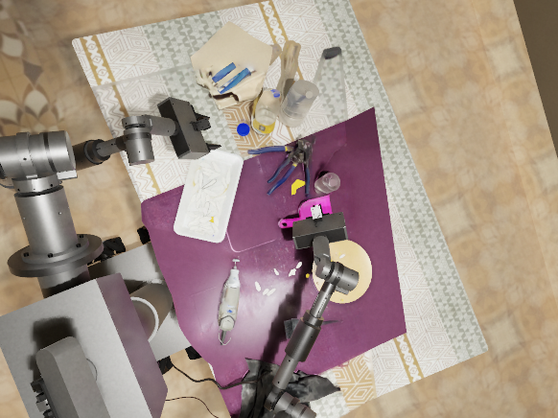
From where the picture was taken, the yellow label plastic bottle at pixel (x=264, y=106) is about 1.27 m away.
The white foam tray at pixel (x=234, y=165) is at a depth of 1.31 m.
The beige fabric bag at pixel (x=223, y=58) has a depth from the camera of 1.32 m.
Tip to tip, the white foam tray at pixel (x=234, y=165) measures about 0.29 m.
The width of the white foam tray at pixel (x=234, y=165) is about 0.16 m.
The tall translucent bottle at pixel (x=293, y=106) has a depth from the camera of 1.30 m.
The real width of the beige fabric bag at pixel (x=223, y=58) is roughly 0.23 m.
